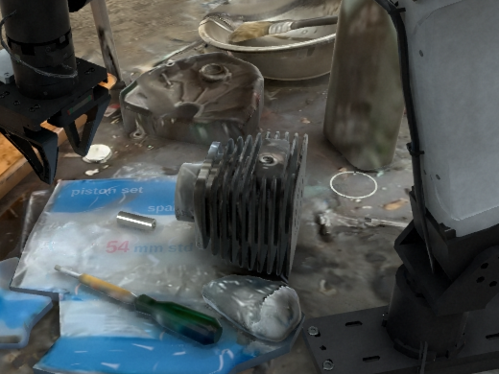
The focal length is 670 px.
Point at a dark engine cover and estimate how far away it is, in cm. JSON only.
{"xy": [177, 90], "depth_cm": 93.2}
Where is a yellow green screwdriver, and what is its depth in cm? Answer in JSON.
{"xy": [174, 321], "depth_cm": 60.3}
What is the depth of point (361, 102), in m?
0.772
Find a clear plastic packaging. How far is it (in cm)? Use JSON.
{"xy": [258, 303], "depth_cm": 60.1}
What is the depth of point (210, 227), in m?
0.645
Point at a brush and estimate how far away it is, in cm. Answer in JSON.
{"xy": [241, 32], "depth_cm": 107.2}
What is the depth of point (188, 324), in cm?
59.6
